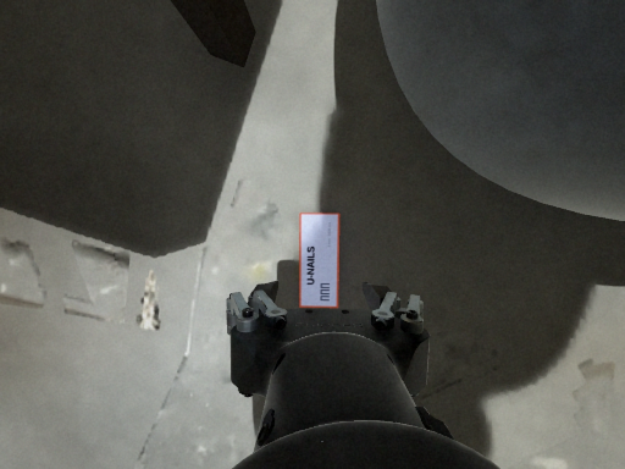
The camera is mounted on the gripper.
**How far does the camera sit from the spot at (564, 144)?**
Approx. 121 mm.

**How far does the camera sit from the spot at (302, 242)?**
Approx. 265 mm.

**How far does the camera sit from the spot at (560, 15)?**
Approx. 84 mm.

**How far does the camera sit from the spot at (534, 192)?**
Approx. 193 mm.

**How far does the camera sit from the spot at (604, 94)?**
Approx. 91 mm.

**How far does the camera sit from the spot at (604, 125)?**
Approx. 100 mm.

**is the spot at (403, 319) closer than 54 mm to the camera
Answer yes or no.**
No.

